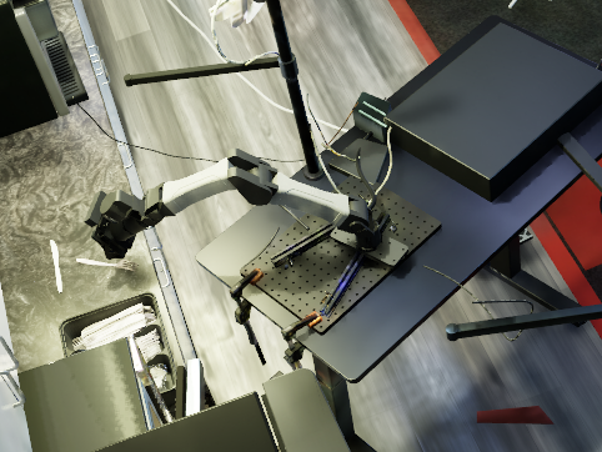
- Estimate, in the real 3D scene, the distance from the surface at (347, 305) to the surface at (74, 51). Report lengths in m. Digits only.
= 1.33
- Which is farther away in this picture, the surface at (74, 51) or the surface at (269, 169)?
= surface at (74, 51)
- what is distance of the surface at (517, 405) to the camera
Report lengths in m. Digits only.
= 3.42
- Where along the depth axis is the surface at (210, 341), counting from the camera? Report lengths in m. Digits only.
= 3.76
